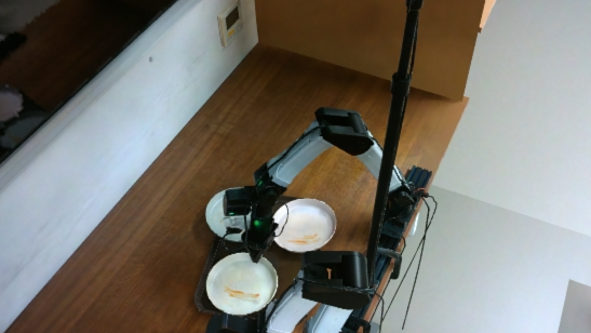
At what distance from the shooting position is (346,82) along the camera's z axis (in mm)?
2167

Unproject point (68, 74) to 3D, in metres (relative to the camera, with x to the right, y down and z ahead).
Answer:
(-0.558, -0.227, 1.532)

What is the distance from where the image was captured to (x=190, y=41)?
6.275 ft

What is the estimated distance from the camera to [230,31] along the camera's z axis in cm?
208.6

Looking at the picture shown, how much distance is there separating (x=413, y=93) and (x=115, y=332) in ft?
4.00

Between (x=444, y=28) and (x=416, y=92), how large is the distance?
275 millimetres

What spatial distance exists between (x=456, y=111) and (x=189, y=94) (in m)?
0.88

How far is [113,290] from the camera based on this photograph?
5.375 ft

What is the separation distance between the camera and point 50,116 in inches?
59.91

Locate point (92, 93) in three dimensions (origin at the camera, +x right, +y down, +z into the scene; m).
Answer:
(-0.527, -0.189, 1.615)

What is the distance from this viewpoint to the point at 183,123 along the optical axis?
6.667 ft

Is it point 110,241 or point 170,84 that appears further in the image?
point 170,84

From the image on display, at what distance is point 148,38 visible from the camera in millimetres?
1763

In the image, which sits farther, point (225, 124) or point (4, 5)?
point (225, 124)

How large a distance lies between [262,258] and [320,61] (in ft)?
2.89

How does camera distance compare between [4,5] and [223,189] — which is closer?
[4,5]

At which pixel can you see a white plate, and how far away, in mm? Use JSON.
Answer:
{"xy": [246, 279], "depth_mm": 1640}

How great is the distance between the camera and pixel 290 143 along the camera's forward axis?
6.490 feet
